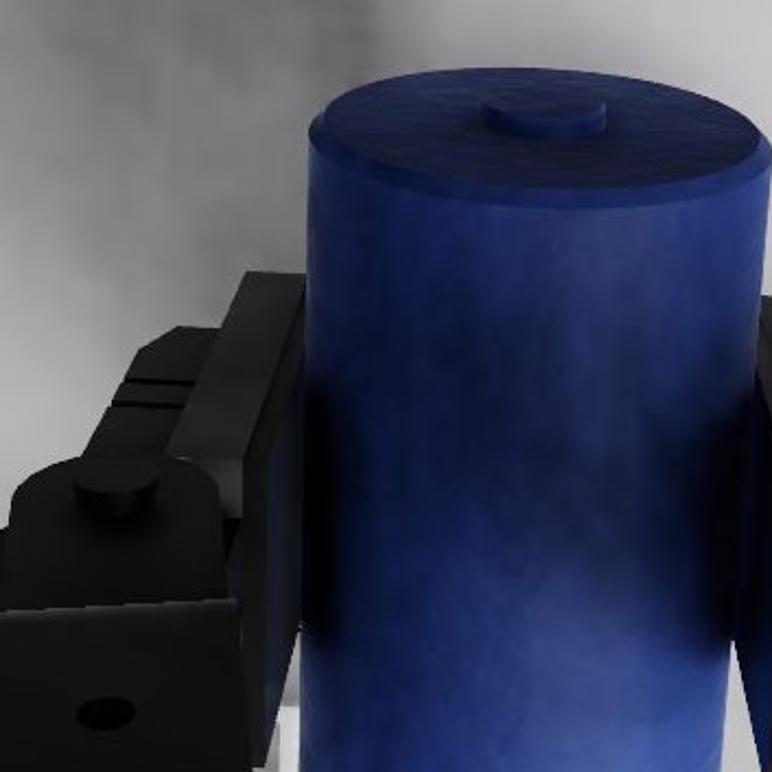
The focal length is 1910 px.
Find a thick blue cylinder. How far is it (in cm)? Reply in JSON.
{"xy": [532, 624], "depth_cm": 12.8}
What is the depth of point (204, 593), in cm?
10.2
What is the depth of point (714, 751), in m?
0.141
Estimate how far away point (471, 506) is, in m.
0.126
